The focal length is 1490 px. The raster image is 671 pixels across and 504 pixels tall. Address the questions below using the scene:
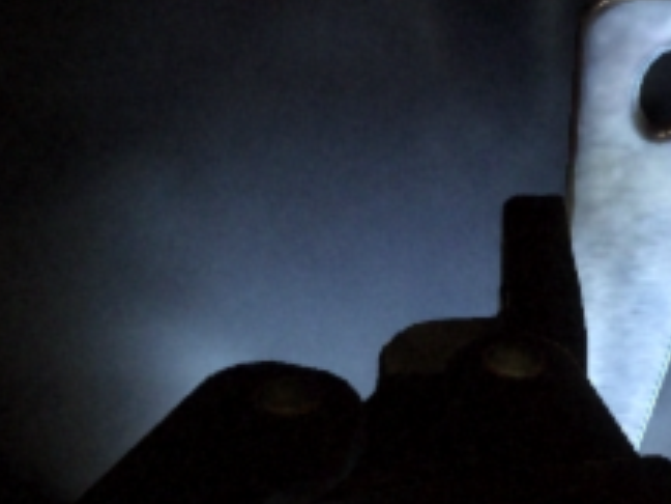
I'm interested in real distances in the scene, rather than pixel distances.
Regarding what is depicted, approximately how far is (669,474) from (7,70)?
9.3cm

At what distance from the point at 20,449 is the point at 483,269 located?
0.089 metres

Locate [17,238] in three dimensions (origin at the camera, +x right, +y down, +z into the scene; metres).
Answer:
(-0.040, -0.002, 0.191)

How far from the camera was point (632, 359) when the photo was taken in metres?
0.202

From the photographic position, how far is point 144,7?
154 millimetres

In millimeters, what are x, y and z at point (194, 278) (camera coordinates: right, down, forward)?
(-18, 3, 196)

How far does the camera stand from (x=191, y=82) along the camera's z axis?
0.538 feet

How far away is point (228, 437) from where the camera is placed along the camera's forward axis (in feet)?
0.373

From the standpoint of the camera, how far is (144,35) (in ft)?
0.518

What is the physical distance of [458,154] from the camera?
0.172 m

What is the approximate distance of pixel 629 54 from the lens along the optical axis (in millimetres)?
151

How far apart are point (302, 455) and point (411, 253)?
79 mm

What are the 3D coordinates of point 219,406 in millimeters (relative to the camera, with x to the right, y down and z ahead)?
(-9, 12, 118)

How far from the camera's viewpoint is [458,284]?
0.195 metres

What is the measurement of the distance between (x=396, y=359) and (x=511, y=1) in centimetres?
4.0

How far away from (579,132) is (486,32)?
17 millimetres

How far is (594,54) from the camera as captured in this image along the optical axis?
5.97 inches

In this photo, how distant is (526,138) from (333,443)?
0.065 metres
